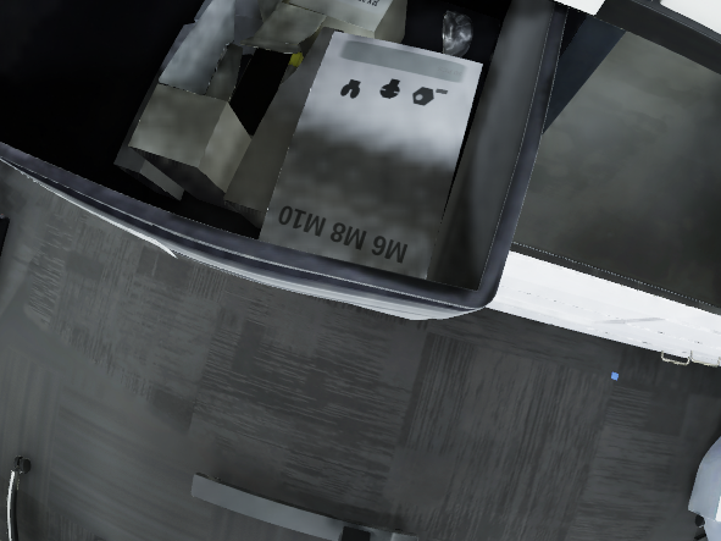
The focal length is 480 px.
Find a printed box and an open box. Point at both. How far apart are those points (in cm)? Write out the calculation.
Printed box: at (373, 178), depth ≈ 32.7 cm
Open box: at (176, 134), depth ≈ 30.8 cm
Difference across the image ≈ 15.0 cm
Depth difference = 32.7 − 30.8 = 1.9 cm
Distance = √(difference across the image² + depth difference²) = √(15.0² + 1.9²) = 15.1 cm
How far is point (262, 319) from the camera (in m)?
1.303
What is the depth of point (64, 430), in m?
1.157
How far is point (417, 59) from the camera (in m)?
0.348
